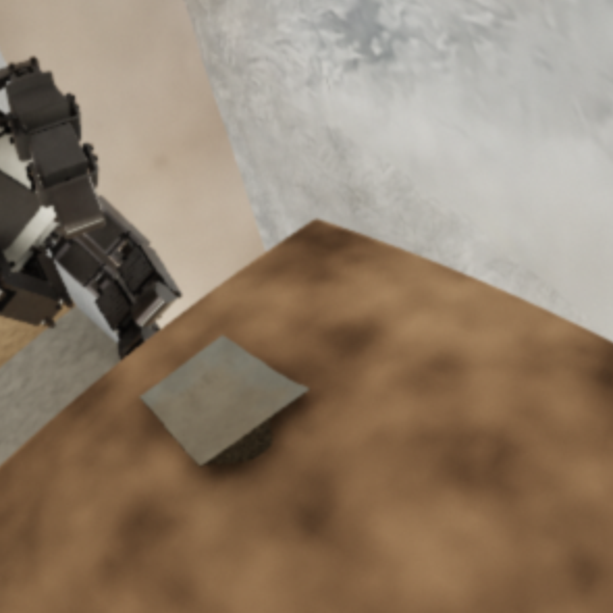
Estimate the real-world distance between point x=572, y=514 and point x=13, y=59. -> 1684 mm.
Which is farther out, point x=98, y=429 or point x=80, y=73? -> Point x=80, y=73.
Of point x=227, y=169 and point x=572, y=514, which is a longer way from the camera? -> Point x=227, y=169.
